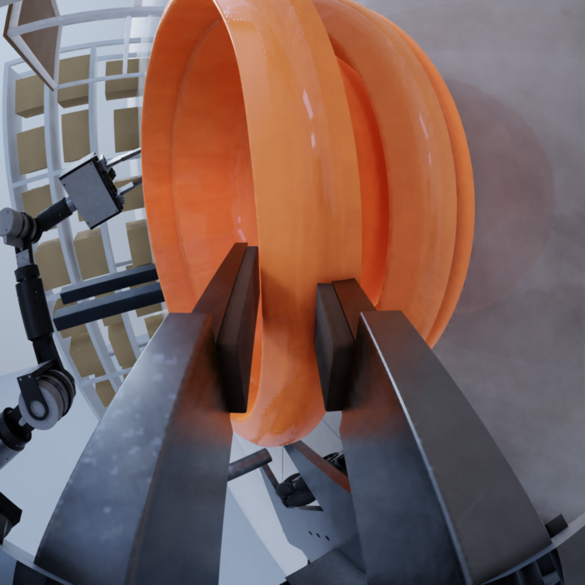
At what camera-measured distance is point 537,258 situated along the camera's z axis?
146mm

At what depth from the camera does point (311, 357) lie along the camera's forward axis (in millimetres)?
67

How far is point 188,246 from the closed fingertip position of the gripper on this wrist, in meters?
0.242

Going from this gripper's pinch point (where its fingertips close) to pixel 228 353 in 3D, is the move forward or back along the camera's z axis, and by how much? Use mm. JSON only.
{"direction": "back", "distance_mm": 44}

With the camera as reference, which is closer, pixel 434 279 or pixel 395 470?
pixel 395 470

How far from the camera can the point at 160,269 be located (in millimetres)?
284

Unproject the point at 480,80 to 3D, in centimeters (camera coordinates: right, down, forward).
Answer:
(13.5, -15.2, 13.6)

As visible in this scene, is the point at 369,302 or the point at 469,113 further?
the point at 469,113

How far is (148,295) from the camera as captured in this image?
90.4 centimetres

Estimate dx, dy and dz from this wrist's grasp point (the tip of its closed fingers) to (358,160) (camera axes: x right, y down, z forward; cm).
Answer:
(2.5, -3.8, 0.5)

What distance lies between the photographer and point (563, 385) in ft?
0.450

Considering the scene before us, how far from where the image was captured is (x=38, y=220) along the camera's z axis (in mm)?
419

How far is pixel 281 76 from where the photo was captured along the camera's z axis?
46 millimetres

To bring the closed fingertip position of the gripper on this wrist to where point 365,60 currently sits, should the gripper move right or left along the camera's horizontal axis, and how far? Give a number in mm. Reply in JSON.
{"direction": "right", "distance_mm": 29}

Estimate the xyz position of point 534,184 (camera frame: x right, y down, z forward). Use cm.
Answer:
(16.0, -7.1, 13.4)

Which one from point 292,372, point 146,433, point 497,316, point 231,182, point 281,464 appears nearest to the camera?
point 146,433

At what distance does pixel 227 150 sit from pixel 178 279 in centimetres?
14.6

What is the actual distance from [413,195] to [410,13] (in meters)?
0.229

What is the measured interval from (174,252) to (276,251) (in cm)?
26.5

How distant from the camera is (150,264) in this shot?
1.109 metres

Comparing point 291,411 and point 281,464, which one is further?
point 281,464

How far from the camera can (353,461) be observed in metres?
0.037

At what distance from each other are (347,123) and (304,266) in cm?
3.0

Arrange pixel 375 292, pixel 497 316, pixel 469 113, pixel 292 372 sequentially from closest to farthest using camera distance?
pixel 292 372 → pixel 375 292 → pixel 469 113 → pixel 497 316

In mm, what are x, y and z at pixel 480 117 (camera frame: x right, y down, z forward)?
(135, -126, 149)

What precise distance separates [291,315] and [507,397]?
229 mm

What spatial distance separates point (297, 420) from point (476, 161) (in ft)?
0.676
